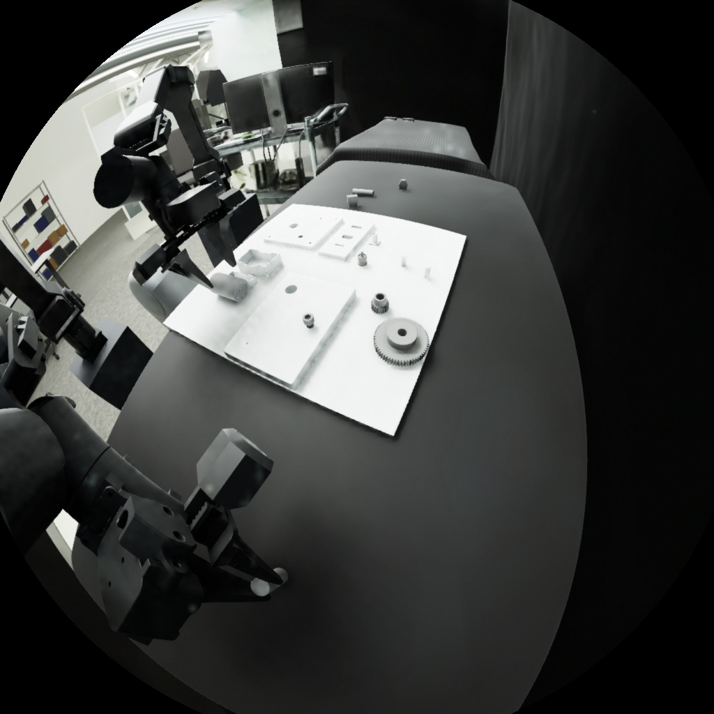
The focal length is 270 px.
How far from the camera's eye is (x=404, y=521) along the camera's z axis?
205 millimetres

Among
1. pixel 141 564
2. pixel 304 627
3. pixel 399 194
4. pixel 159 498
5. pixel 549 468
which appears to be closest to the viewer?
pixel 141 564

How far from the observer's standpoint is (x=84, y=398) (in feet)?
3.84

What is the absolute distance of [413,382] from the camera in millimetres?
274

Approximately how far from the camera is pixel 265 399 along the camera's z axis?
0.913ft

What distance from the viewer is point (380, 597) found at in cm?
16.6

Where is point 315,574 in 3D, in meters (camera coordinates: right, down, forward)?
(-0.037, 0.192, 0.180)

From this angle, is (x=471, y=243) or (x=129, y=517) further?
(x=471, y=243)

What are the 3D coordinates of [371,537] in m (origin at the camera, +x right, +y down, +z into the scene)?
(0.013, 0.158, 0.199)

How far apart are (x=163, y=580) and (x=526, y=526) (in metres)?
0.28

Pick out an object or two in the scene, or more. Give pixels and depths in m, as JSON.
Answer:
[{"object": "large gray gear", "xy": [401, 348], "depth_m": 0.282}, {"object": "cart", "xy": [318, 128], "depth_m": 1.007}, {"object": "thick gray cylinder", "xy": [219, 282], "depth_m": 0.339}, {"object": "monitor", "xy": [260, 107], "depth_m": 0.891}]

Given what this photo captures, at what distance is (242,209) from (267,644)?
83.9 cm

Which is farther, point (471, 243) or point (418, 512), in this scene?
point (471, 243)

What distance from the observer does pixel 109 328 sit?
0.37m

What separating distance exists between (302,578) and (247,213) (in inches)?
30.73

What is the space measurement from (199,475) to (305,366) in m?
0.17

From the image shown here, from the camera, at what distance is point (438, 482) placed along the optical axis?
22.3 cm

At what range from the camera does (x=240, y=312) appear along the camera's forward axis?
34.4cm
